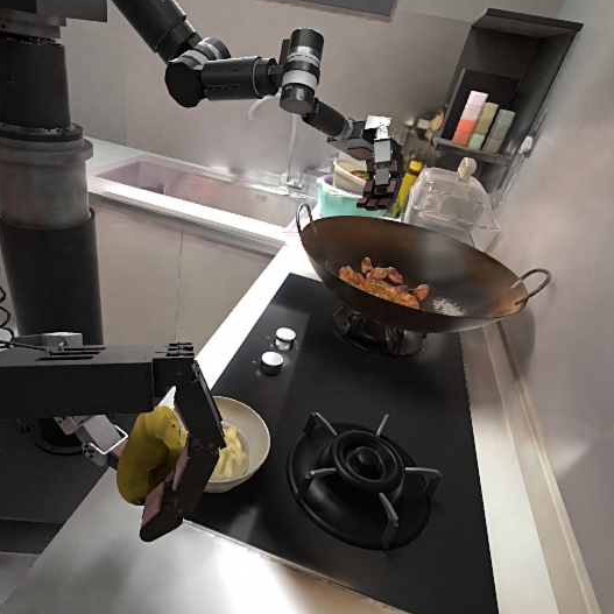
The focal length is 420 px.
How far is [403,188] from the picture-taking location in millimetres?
1689

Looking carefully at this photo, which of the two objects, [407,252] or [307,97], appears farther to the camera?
[407,252]

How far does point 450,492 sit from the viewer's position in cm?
62.2

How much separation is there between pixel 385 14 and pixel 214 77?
917 mm

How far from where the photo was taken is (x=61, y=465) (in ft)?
2.960

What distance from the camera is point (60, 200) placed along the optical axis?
2.231ft

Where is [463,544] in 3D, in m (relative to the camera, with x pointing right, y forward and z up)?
(0.201, 0.551, -0.312)

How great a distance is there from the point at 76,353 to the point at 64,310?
20.23 inches

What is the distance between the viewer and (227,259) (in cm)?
143.9

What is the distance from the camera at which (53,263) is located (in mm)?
710

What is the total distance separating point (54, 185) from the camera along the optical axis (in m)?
0.663

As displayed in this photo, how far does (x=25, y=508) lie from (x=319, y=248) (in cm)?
85.1

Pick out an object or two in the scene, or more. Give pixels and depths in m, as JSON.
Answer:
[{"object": "clear steamer lid", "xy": [432, 183], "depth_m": 1.140}, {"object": "dark wok", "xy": [439, 259], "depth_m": 1.064}]

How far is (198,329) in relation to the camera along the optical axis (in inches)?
62.93

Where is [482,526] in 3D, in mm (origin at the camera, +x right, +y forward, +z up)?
(238, 585, -303)

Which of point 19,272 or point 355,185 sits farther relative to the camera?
point 355,185

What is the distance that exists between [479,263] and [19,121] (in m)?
0.928

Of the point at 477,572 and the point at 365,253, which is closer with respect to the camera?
the point at 477,572
